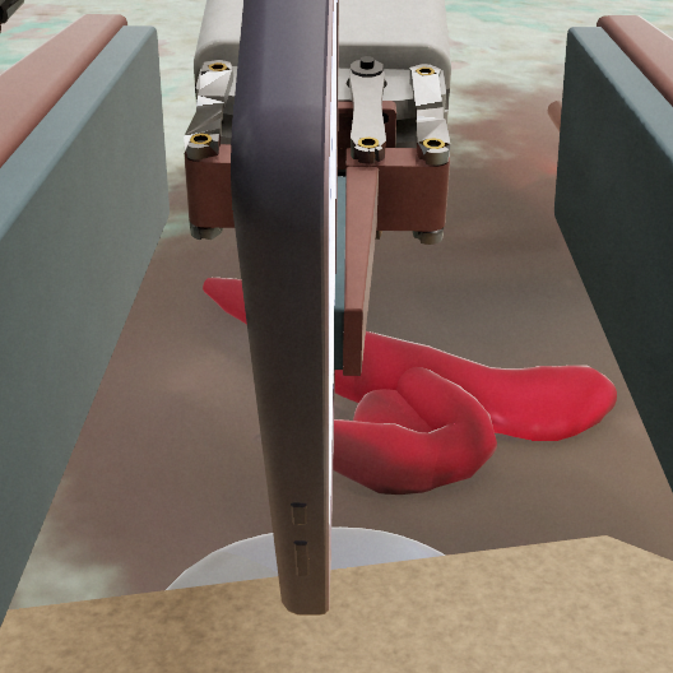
Distance from the smartphone at x=292, y=347 to point x=144, y=165?
Options: 100 mm | 209 mm | 47 mm
47 mm
Please tell me the depth of the smartphone at x=292, y=347 as seen from the camera.
Options: 74 mm | 142 mm
142 mm
Please identify which of point x=10, y=292 and point x=144, y=165 is nearest the camera.
Options: point x=10, y=292 | point x=144, y=165
point x=10, y=292
Let me know the depth of point x=86, y=38.
Options: 95 mm | 174 mm | 51 mm | 321 mm
95 mm
Find the depth of point x=92, y=79.
Options: 86 mm | 173 mm
86 mm
the depth at point x=10, y=617?
Options: 937 mm | 543 mm | 315 mm | 1617 mm
315 mm
